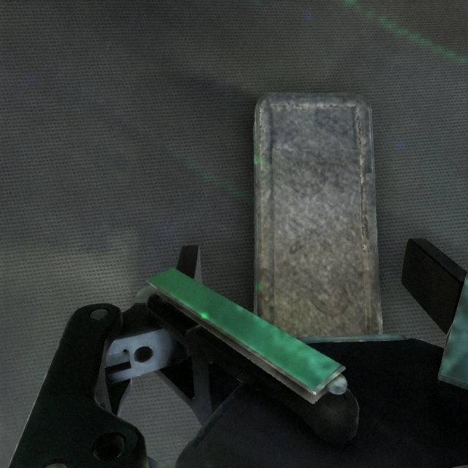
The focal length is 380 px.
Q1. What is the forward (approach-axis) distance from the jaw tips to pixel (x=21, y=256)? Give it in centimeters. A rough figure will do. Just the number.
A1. 1

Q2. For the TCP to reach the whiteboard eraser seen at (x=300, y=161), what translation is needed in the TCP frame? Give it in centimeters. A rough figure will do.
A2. right 0, up 4, forward 1

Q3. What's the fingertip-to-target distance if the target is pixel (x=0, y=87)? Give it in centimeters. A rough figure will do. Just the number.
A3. 16

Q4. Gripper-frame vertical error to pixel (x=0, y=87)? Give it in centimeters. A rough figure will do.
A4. up 7

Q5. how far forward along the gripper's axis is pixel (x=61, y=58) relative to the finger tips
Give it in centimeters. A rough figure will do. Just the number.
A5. 6

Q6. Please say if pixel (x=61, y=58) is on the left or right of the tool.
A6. left

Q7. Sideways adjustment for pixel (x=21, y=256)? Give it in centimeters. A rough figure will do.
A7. left 13

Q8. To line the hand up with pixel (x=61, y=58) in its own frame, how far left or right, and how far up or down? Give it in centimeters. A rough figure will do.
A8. left 11, up 8

